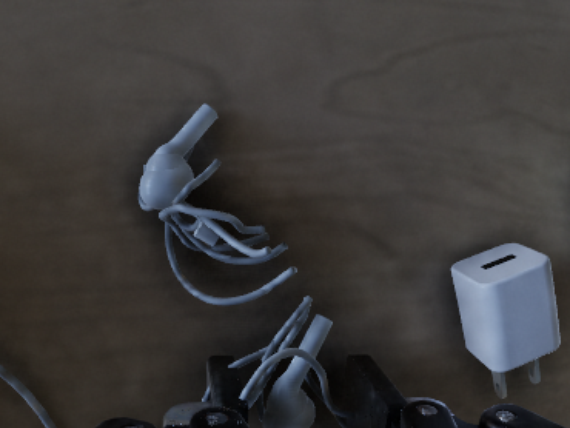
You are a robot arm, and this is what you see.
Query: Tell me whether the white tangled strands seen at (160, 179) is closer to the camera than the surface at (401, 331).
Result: yes
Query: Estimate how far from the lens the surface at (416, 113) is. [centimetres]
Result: roughly 16.8 cm
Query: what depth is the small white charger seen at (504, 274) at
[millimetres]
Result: roughly 154 mm
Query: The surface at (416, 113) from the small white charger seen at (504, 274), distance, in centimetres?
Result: roughly 5.2 cm
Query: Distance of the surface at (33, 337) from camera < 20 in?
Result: yes
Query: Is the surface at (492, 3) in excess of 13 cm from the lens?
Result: yes
